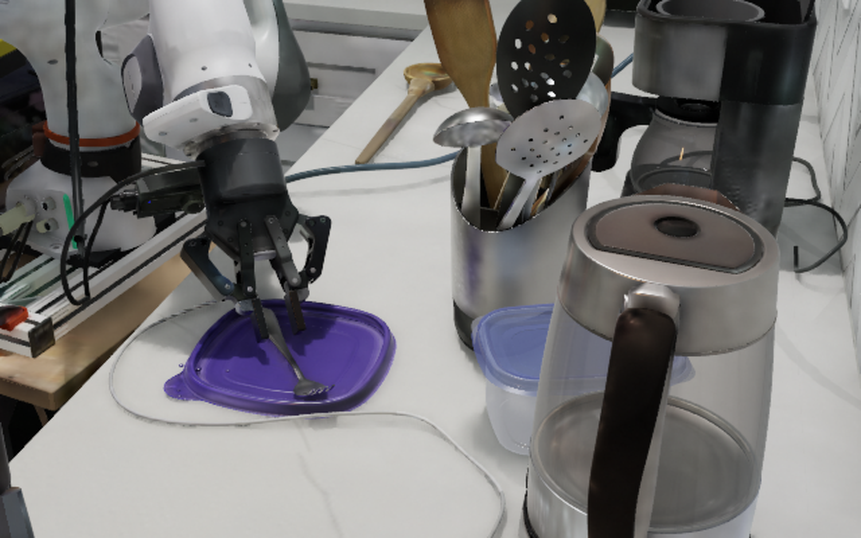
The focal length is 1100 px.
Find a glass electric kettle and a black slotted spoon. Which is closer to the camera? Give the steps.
Glass electric kettle: pixel (641, 390), depth ≈ 58.0 cm
Black slotted spoon: pixel (579, 49), depth ≈ 74.6 cm
Compare the depths: 58.0 < 74.6
Answer: glass electric kettle
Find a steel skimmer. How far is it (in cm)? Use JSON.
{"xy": [544, 163], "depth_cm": 81.5}
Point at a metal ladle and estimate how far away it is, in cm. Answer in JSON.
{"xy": [466, 131], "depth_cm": 85.0}
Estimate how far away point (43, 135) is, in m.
1.435
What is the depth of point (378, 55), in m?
2.049
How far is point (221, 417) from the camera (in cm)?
88.8
